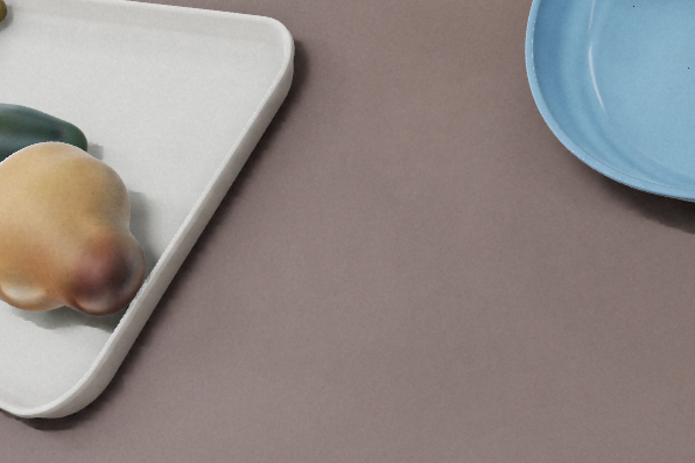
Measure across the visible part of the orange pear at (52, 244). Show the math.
Real span ≈ 7.7 cm
Opposite edges: (47, 310), (61, 142)
Span in pixels = √((61 − 47)² + (310 − 142)²) = 169 px
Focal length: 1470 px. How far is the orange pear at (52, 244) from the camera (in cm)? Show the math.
Distance = focal length × real span ÷ span in pixels = 1470 × 7.7 ÷ 169 = 67.0 cm
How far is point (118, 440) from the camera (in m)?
0.620
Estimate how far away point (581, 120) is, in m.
0.555
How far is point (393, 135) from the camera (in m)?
0.632
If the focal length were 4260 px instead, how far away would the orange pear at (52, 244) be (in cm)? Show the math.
Distance = focal length × real span ÷ span in pixels = 4260 × 7.7 ÷ 169 = 194.1 cm
